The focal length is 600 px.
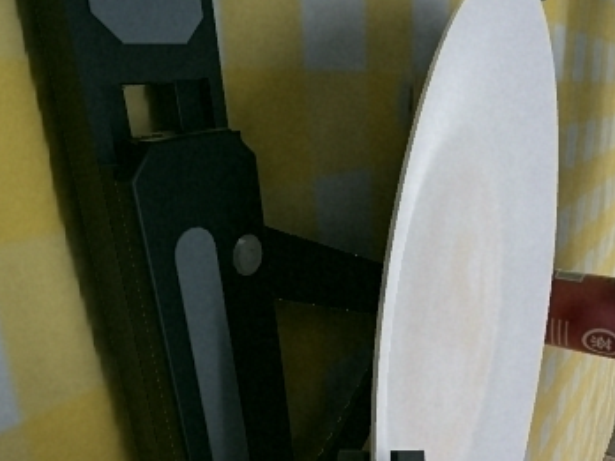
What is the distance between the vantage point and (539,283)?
265mm

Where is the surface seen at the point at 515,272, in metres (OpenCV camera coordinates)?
(0.091, 0.018, 0.251)

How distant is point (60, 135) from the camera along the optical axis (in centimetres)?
10.5

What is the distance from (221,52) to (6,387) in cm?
7.4

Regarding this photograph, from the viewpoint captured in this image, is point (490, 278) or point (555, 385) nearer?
point (490, 278)

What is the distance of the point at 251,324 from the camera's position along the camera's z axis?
0.392 feet

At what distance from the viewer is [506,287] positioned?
248mm

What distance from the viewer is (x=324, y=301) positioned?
0.495 ft

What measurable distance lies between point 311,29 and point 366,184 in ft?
0.151

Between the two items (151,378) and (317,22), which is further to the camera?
(317,22)

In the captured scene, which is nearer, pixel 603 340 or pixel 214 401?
pixel 214 401

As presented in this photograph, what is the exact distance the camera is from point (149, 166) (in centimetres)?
9.8

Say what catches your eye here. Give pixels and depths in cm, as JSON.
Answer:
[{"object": "white plate", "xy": [492, 46], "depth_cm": 16.4}]

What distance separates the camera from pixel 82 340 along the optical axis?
109 mm

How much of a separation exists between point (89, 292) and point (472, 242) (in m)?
0.129

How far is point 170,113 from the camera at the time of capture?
4.52 inches

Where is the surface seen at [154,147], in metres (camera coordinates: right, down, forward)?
(-0.023, -0.012, 0.099)

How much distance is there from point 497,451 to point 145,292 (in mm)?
187
